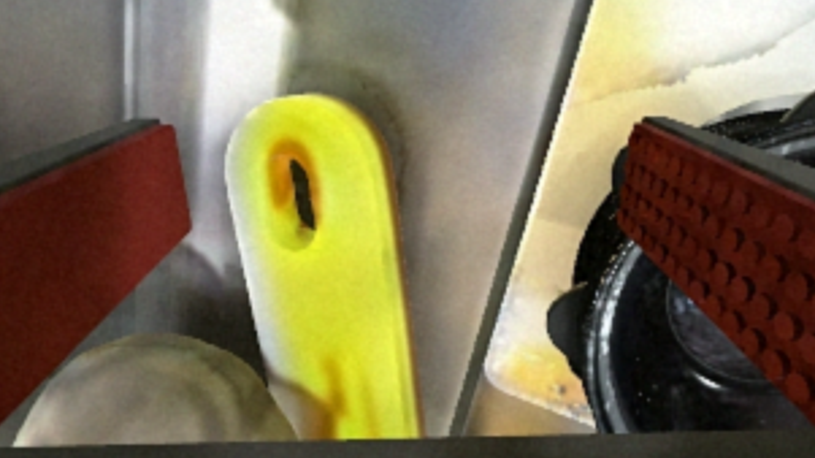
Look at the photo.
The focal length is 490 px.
remaining end effector advance to the sink basin at <499, 410> - 0.126 meters
gripper-frame in-plane fingertip move to the sink basin at <499, 410> - Right: 0.054 meters and down: 0.197 meters
fingers to the point at <699, 380> forward along the approach axis - 0.106 meters
the point at <699, 380> vertical offset from gripper line, tool frame - Down: 0.159 meters
the point at <699, 380> offset from gripper (L/R) - Right: 0.159 meters
